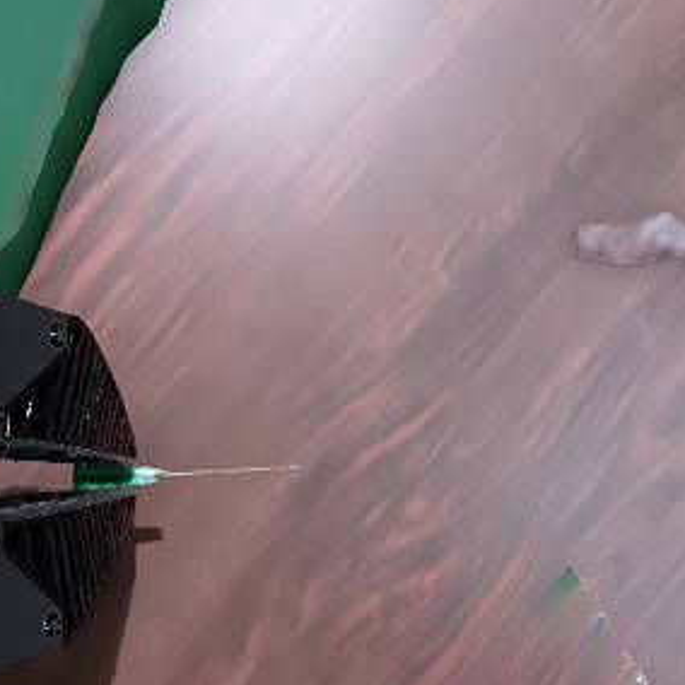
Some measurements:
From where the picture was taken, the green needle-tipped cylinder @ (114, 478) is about 19.7 cm away.
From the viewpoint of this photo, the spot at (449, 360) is 25.0 cm away.
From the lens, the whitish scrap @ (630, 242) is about 26.0 cm away.
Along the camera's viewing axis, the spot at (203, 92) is 24.4 cm out.
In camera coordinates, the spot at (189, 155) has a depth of 24.2 cm.
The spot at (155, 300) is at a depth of 23.6 cm.
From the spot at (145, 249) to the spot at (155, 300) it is 1.5 cm.
